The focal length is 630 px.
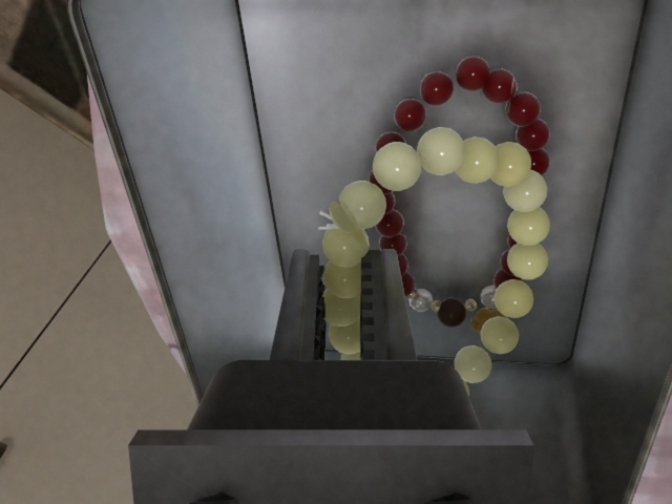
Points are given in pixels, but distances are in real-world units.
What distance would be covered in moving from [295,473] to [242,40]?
136mm

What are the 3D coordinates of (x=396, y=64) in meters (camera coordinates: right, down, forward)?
(0.015, -0.046, 0.156)

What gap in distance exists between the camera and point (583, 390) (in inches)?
7.38

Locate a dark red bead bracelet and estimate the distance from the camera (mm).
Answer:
(478, 77), 144 mm

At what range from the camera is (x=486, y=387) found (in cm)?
20.5

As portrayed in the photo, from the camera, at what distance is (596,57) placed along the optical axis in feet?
0.481

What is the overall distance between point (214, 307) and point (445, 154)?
64 millimetres

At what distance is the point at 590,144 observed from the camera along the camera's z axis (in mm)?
160

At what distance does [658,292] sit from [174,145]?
0.099 m

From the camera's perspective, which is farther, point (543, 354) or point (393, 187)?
point (543, 354)

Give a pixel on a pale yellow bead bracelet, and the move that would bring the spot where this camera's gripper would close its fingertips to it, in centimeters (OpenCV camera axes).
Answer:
(438, 146), offset (1.8, -3.0, -1.5)

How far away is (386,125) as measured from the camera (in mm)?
166

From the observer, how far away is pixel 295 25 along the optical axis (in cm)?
15.4

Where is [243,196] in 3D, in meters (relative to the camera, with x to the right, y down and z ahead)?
(-0.024, -0.014, 0.164)

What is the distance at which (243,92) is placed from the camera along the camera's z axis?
16.1 cm

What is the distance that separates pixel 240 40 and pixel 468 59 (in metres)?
0.056

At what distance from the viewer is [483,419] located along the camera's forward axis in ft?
0.640

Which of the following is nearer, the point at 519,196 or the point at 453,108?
the point at 519,196

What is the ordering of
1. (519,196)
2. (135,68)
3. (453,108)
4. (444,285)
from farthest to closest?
(444,285), (453,108), (519,196), (135,68)
